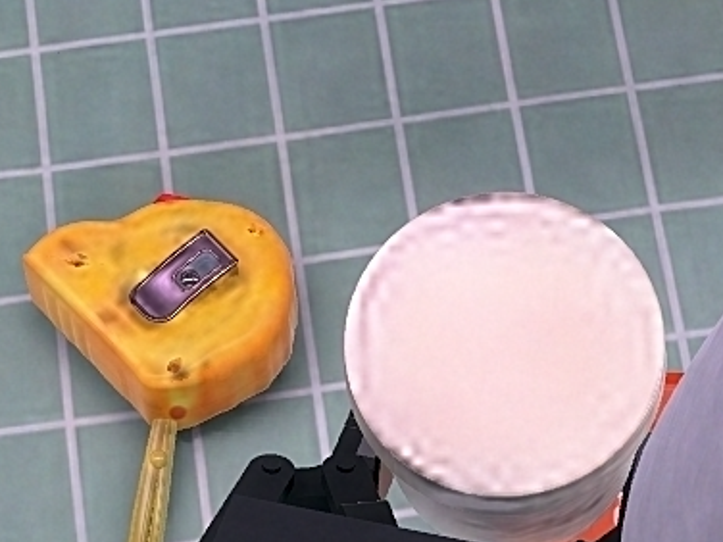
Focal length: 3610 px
Checking: how far is the yellow tape measure near column 137, row 316 from my camera right now? Approximately 1.104 m
Measure how far the yellow tape measure near column 137, row 316 and point column 489, row 441 are from each other. Approximately 0.266 m
Under 0.4 m from the camera, point column 537, row 412? No
Next: depth of point column 125, row 254 minus depth of point column 548, row 468. Approximately 0.259 m
depth of point column 385, row 479 Approximately 0.952 m
